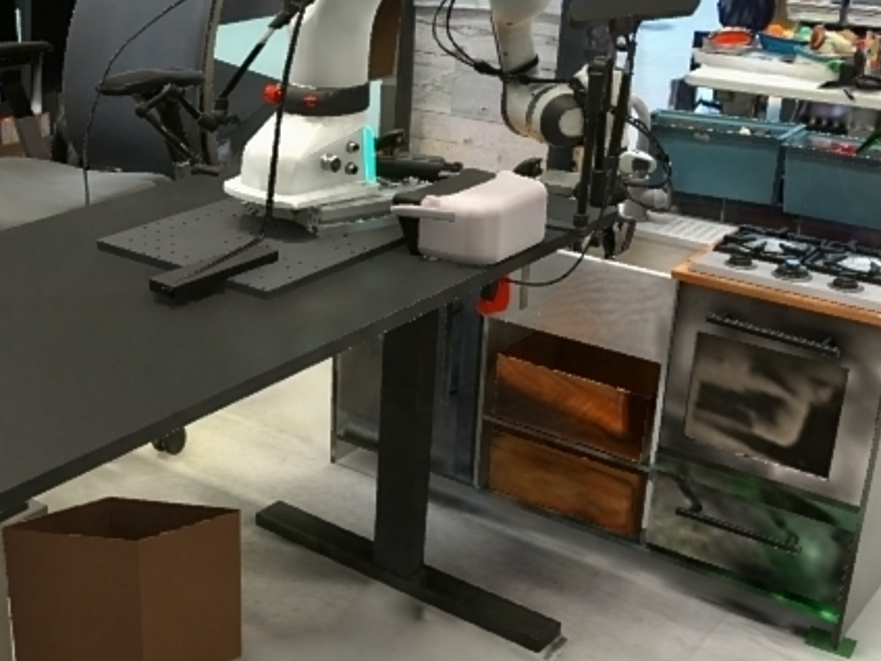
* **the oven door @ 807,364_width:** 0.3 meters
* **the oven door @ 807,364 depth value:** 2.0 meters
